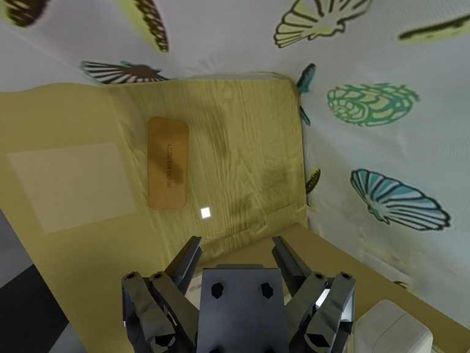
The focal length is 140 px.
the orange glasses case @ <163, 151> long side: 16 cm
